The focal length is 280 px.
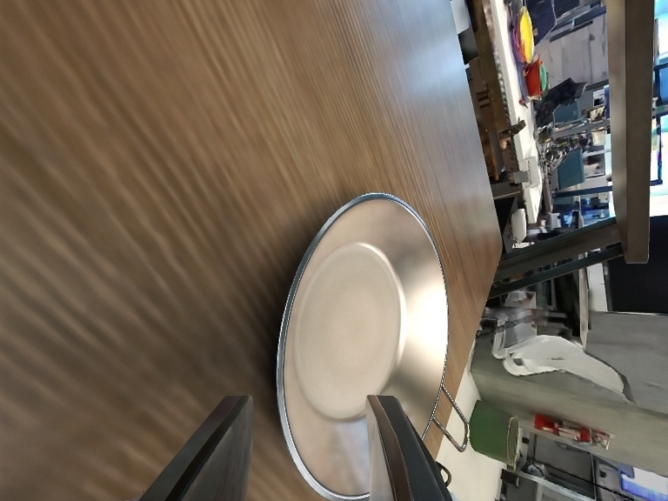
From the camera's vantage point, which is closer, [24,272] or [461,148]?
[24,272]

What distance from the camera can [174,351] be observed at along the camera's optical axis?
88 millimetres

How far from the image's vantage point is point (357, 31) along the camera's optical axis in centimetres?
16.4

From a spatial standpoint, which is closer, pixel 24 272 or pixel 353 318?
pixel 24 272

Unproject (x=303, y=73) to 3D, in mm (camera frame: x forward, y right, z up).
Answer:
(132, -14, 84)

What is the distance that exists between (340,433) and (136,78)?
0.518 feet

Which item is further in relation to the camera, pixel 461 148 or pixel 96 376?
pixel 461 148

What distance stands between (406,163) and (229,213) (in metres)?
0.143

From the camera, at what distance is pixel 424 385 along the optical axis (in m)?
0.170

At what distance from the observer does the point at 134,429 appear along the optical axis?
80 mm

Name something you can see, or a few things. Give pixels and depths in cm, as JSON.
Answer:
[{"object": "metal pan", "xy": [367, 310], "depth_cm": 15.8}]

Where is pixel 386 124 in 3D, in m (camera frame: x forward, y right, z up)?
(0.184, 0.035, 0.083)

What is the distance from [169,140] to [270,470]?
0.127 meters

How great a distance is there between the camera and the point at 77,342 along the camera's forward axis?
0.072 meters

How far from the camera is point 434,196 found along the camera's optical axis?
234mm

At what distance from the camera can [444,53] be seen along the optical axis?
262 mm

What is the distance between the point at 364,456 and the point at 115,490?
96 millimetres

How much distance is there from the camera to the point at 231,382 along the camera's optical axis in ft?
0.331
